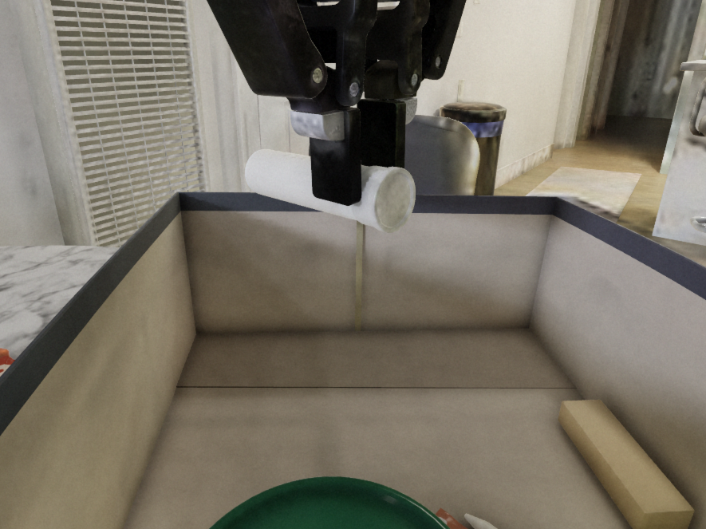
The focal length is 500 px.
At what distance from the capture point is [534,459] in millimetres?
278

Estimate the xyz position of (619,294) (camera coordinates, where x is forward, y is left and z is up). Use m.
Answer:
(0.301, -0.157, -0.018)

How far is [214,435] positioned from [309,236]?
148mm

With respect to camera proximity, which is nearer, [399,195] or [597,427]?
[399,195]

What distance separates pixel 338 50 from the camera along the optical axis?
169 millimetres

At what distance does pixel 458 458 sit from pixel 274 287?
0.176m

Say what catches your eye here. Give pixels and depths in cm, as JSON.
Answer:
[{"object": "wooden block", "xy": [644, 481], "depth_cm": 24.6}]

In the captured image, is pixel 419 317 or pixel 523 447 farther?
pixel 419 317

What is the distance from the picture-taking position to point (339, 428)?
296mm

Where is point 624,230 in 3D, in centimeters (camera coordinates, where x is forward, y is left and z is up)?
(29.9, -15.8, 2.0)

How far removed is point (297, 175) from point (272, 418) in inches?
6.11

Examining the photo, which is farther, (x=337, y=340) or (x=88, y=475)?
(x=337, y=340)

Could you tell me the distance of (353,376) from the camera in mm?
341

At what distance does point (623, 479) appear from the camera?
0.811 ft

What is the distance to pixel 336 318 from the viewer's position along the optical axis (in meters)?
0.391

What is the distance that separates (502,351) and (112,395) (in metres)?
0.266

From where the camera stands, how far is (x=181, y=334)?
0.342m

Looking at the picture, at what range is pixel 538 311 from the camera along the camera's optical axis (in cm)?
39.1
